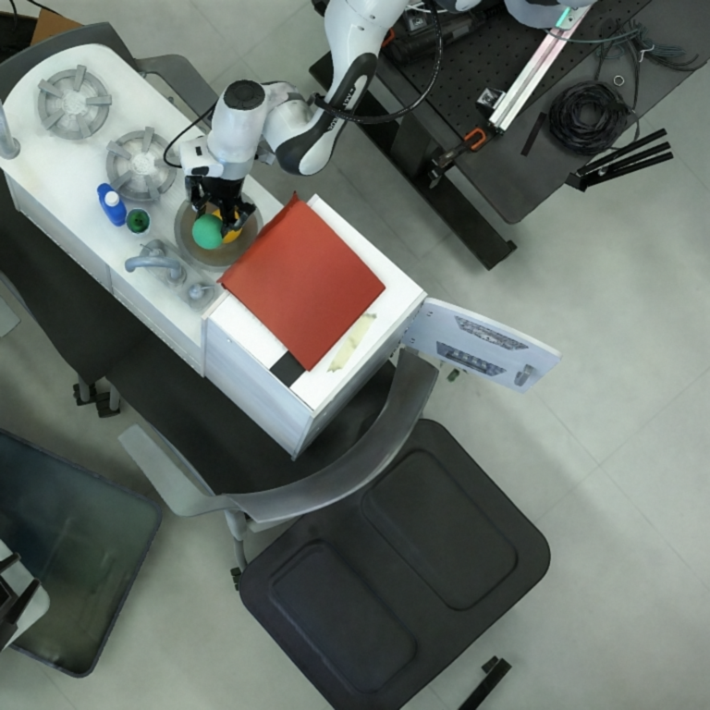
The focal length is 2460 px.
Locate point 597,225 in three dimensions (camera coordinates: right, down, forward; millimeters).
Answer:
(543, -291, 5495)

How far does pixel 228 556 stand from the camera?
5330mm

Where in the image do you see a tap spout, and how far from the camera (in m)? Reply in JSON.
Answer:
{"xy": [145, 260], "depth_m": 4.356}

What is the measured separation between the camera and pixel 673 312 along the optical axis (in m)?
5.48

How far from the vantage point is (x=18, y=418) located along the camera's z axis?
5.34 metres

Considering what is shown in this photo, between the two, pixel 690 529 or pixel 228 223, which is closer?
pixel 228 223

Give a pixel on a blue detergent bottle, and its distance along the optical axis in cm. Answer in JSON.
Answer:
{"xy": [116, 211], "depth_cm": 443.2}

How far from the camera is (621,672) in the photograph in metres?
5.36

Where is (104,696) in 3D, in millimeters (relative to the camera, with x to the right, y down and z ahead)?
(-536, 733, 5268)

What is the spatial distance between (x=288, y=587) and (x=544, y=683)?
2.188 feet

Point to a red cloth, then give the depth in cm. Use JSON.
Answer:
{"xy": [292, 298], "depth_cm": 413.8}

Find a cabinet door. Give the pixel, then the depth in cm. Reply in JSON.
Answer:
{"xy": [484, 341], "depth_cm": 427.6}

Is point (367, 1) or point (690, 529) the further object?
point (690, 529)

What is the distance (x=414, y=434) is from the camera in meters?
5.11

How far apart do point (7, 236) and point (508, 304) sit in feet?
3.82

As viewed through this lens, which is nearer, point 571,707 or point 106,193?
point 106,193

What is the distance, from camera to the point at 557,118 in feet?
15.47

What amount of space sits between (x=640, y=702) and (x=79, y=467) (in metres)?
1.32

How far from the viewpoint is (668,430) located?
5.44 metres

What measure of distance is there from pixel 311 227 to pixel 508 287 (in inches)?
53.94

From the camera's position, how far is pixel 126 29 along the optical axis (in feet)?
17.98

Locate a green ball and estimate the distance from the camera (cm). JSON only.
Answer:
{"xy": [207, 228], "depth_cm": 445.1}
